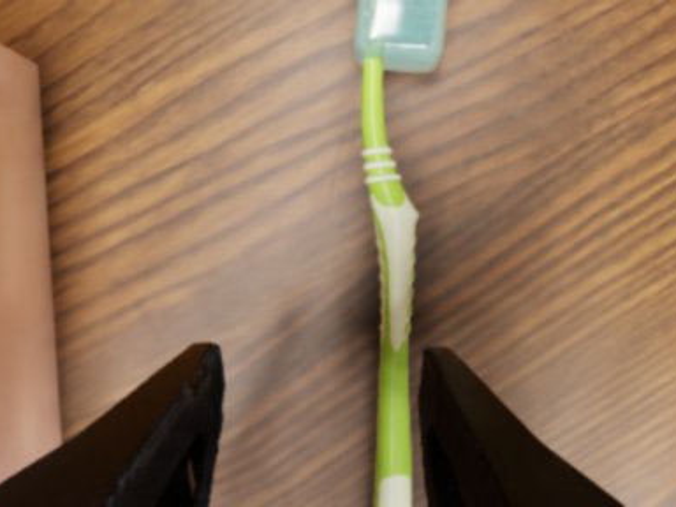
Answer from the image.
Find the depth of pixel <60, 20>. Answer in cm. 15.9 cm
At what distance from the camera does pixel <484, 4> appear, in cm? 15.4 cm
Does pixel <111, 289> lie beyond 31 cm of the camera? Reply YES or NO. NO
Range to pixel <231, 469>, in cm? 15.8 cm
